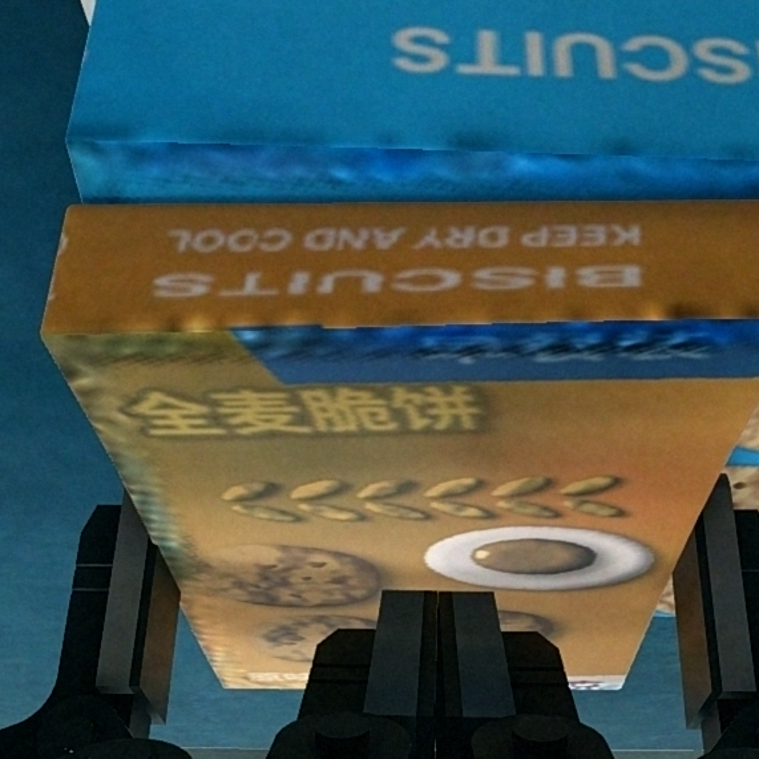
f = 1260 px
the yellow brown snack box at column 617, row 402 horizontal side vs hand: right
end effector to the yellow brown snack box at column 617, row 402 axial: 1.4 cm
